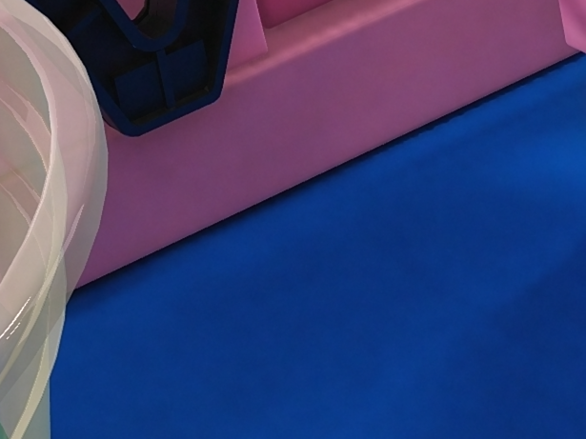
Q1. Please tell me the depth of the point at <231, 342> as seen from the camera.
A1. 25.7 cm

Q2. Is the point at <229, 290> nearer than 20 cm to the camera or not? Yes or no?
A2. No

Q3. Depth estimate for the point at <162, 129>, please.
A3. 27.0 cm

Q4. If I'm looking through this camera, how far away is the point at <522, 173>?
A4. 27.5 cm

